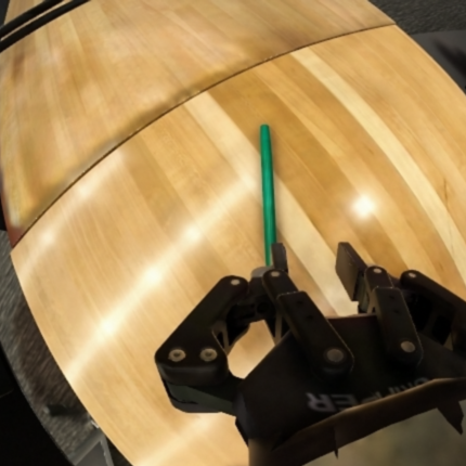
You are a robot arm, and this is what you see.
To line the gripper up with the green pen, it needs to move 2 centimeters left.
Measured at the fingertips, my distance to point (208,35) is 29 centimeters.
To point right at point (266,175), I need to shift 3 centimeters left and 4 centimeters up.
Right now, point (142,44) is 32 centimeters from the gripper tips.
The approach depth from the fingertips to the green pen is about 5 centimeters.
